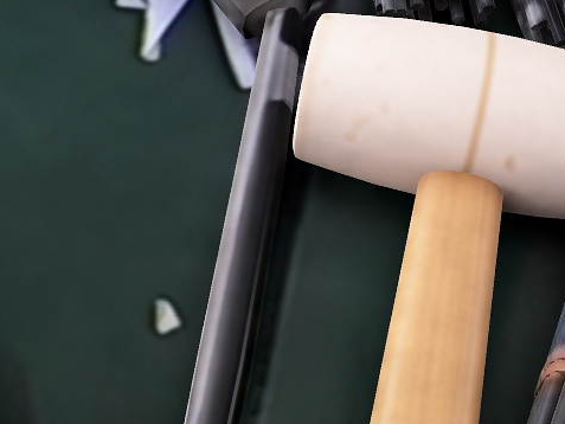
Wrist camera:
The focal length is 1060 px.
How much distance separates the camera from pixel <342, 123>? I need it in centimetres. A rough figure will do. Tell me briefly. 25 cm, roughly.
What distance is the white mallet at <408, 83> from the camera at? I need it in centimetres. A rough figure will do. Tell me briefly. Around 25 cm.
Tell me the distance between pixel <287, 152> and the white mallet at <408, 83>. I need it in centimetres. A rough figure will do. Answer in a sentence. My estimate is 5 cm.
Roughly how far is pixel <435, 145> from pixel <325, 39> in the actual scene? I need it in centimetres. A rough figure will do. Tell me briefly. Best guess: 4 cm.
Pixel <564, 193> to pixel <342, 123>, how far? I need it in centimetres. A rough figure will do. Answer in a sentence. I get 6 cm.
